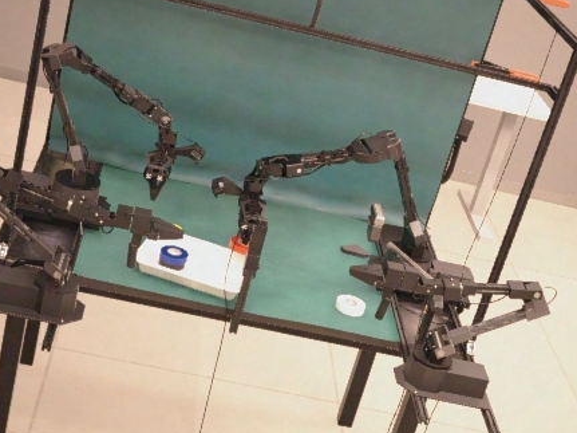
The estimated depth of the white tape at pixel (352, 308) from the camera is 2.93 meters.
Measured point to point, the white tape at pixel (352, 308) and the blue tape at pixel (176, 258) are 0.48 meters apart.
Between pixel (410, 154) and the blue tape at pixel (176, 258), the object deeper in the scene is pixel (410, 154).
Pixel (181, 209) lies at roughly 3.26 meters from the camera.
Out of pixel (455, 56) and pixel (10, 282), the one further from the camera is pixel (455, 56).
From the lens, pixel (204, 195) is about 3.40 meters away.
